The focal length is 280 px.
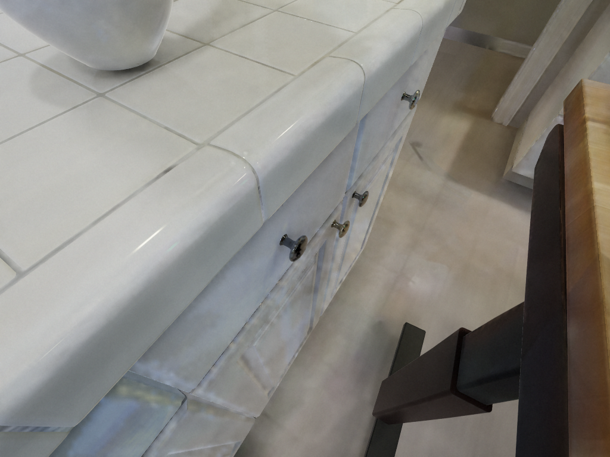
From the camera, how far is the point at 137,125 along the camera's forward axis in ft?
0.638

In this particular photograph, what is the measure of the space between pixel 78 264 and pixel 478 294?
129.7 cm

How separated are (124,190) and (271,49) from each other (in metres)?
0.197

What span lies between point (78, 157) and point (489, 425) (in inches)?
46.87

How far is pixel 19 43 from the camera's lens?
26.2 centimetres

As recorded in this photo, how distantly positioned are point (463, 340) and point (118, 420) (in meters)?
0.426

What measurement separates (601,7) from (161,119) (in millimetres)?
2036

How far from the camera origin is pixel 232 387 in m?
0.402

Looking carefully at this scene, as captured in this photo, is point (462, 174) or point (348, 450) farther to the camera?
point (462, 174)

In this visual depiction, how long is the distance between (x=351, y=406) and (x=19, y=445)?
94.7 cm

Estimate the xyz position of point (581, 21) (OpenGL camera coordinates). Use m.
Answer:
(1.313, 0.985, -1.351)

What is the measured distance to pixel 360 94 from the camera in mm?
267

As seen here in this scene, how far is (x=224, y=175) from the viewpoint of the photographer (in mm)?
167

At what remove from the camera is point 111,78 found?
0.753 ft

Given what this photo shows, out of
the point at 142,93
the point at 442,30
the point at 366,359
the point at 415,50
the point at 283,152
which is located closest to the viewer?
the point at 283,152

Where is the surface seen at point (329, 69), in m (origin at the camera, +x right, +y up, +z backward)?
(0.021, 0.137, -0.244)

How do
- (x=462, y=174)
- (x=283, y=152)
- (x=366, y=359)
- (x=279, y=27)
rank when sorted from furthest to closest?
1. (x=462, y=174)
2. (x=366, y=359)
3. (x=279, y=27)
4. (x=283, y=152)

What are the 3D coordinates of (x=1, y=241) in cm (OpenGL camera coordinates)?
(-14.8, -0.6, -13.9)

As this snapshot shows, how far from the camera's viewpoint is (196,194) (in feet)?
0.516

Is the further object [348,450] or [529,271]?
[348,450]

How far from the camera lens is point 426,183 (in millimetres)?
1482

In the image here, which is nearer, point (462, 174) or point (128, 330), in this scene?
point (128, 330)

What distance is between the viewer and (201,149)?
18.2cm
